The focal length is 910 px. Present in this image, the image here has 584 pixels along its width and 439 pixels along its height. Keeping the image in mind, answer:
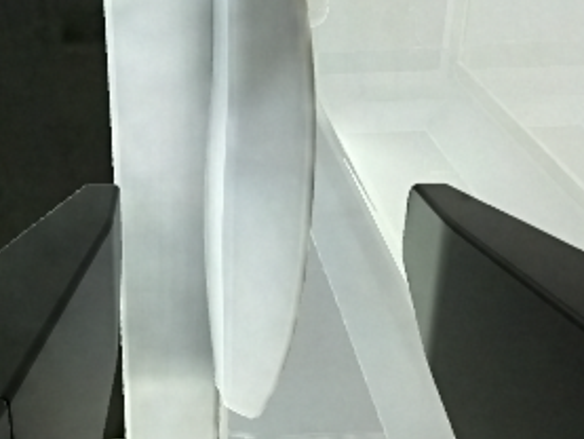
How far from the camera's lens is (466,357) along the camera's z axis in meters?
0.096

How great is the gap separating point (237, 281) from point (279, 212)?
0.043ft

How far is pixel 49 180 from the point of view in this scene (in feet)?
3.751

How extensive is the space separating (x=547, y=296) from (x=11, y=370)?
0.147ft

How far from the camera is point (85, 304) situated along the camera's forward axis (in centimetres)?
8.2

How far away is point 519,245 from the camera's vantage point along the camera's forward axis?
91mm

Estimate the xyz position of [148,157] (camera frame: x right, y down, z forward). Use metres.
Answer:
(-0.021, -0.009, 0.131)

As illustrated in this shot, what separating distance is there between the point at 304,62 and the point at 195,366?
0.057 metres

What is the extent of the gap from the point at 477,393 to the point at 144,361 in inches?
2.50

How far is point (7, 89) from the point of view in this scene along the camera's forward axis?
3.658ft

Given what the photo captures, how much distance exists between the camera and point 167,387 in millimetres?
145

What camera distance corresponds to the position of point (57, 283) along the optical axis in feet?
0.252

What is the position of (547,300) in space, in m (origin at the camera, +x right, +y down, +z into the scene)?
(0.021, 0.007, 0.080)

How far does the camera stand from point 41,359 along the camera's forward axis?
67 mm

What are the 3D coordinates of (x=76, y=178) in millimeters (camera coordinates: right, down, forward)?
(-279, -53, 1150)

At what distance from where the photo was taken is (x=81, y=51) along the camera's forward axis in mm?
1127
